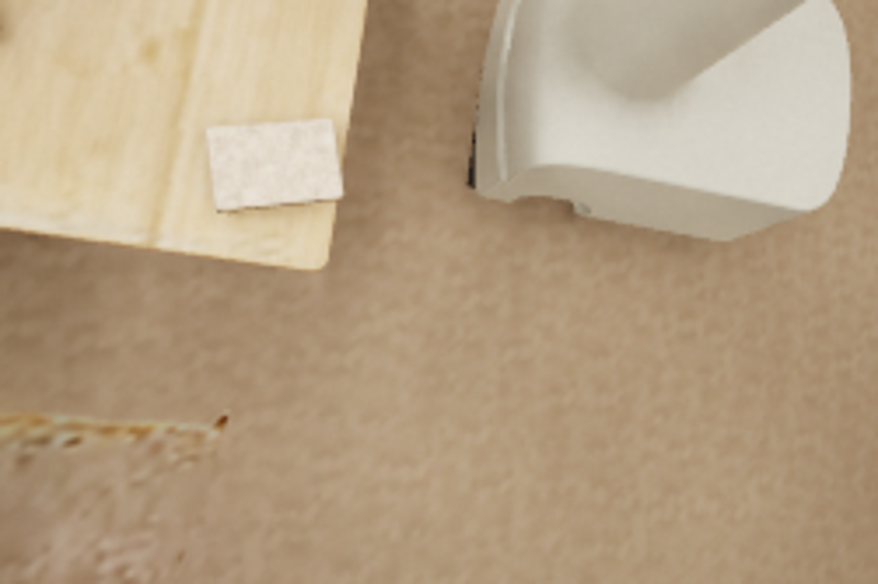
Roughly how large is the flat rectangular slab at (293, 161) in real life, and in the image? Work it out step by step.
Physical size: about 10.5 cm
Endpoints: (210, 170), (339, 157)
Size in the image = sqrt((339 - 210)^2 + (170 - 157)^2) = 130 px
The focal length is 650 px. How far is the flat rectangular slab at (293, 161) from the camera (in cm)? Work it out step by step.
Depth = focal length * physical size / size in the image = 650 * 10.5 / 130 = 52.5 cm
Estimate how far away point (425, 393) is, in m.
1.016
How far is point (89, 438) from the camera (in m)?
0.867
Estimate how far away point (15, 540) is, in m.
0.828
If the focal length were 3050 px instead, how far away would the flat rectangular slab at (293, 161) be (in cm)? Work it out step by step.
Depth = focal length * physical size / size in the image = 3050 * 10.5 / 130 = 246.3 cm
